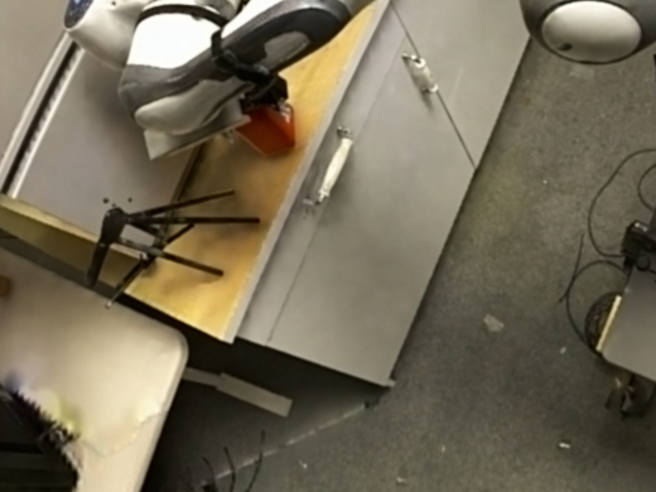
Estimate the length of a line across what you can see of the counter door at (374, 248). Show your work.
Actual size ≈ 60.5 cm
Edge pixels: (325, 365), (438, 96)
Apparent size = √((438 - 325)² + (365 - 96)²) = 292 px
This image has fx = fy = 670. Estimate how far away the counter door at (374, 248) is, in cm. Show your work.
Distance from the camera = focal length × actual size / apparent size = 670 × 60.5 / 292 = 138.8 cm
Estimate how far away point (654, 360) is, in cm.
88.3
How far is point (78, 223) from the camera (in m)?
0.813
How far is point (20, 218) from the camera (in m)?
1.150
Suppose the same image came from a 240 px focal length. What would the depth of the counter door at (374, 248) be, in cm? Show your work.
Distance from the camera = focal length × actual size / apparent size = 240 × 60.5 / 292 = 49.7 cm
